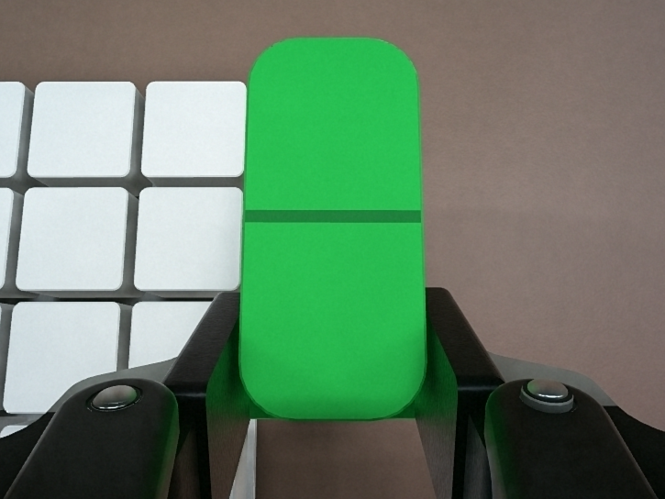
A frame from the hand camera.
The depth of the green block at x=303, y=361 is 79 mm.
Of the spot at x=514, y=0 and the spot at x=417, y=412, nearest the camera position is the spot at x=417, y=412.
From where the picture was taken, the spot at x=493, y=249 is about 178 mm away.
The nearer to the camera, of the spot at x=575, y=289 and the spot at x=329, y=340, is the spot at x=329, y=340.
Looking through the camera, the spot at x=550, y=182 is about 182 mm away.
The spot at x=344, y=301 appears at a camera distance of 81 mm.
